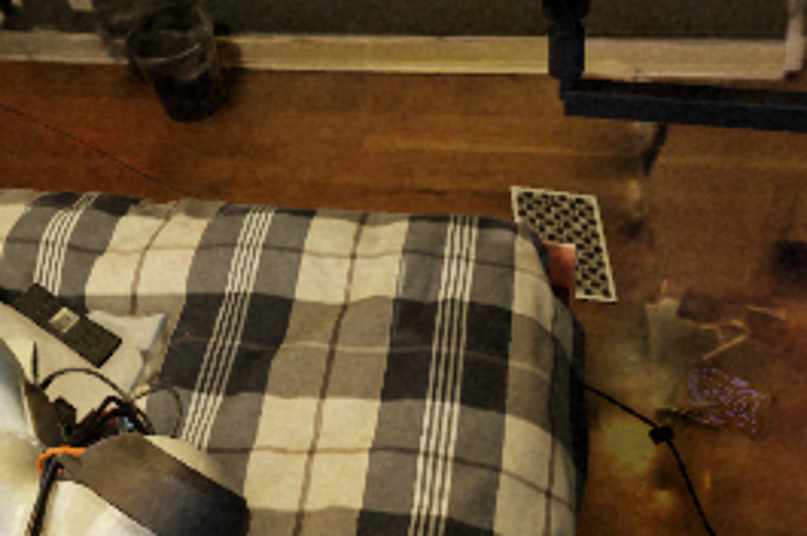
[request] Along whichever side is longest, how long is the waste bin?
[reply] close to 31 cm
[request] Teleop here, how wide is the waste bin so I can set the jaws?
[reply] 19 cm wide.
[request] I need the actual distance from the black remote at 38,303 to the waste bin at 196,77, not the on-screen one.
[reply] ~121 cm
